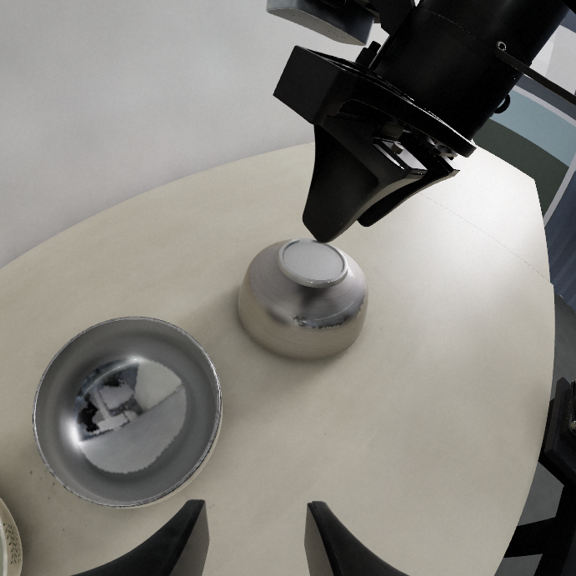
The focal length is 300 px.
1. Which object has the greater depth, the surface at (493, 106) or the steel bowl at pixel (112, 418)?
the steel bowl at pixel (112, 418)
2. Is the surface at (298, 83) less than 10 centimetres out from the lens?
yes
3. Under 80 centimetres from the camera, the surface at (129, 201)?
yes
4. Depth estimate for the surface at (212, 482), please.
18 centimetres
